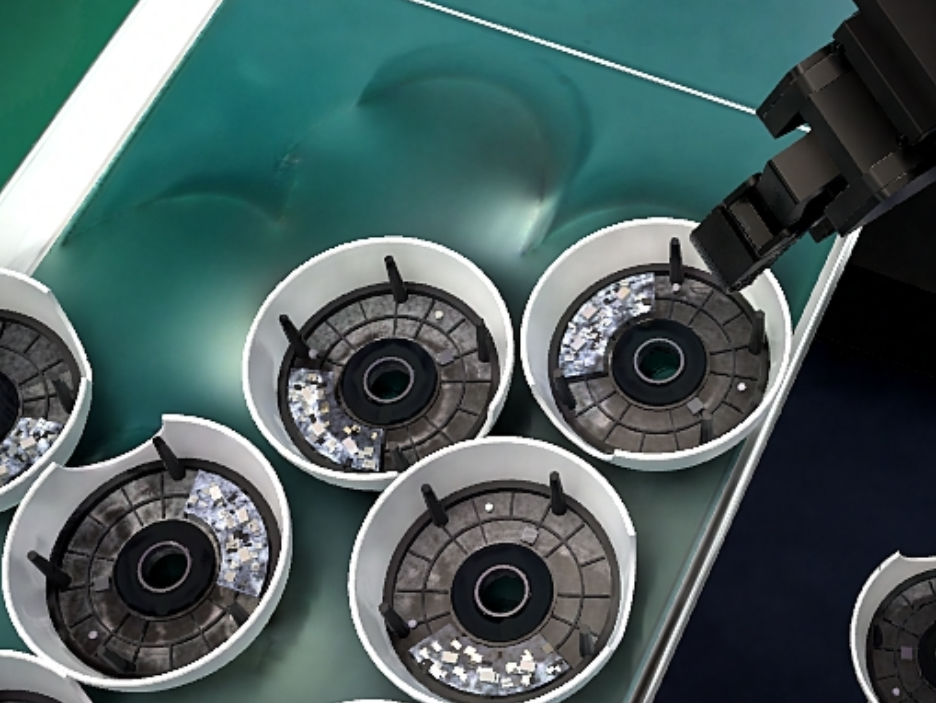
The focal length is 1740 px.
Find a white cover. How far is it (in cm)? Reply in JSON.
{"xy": [613, 378], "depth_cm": 78.5}
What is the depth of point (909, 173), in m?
0.57
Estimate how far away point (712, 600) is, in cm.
151.2
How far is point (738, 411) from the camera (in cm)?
77.6
